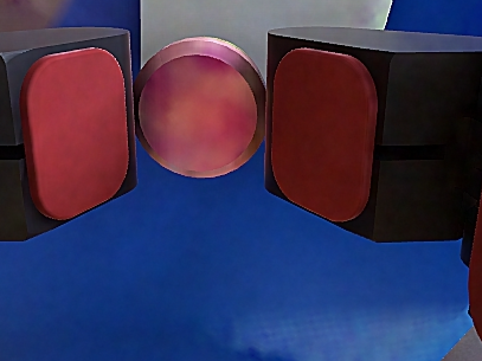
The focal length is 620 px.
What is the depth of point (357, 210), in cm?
12.4
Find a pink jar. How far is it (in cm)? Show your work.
Location: (224, 97)
Opposite edges: (199, 36), (199, 177)
Size in pixels = 177 - 36 = 141 px
Real size ≈ 3.6 cm
Depth = focal length · real size / size in pixels = 620 · 3.6 / 141 = 15.8 cm
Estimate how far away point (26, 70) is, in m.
0.118
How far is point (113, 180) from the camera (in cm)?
14.4
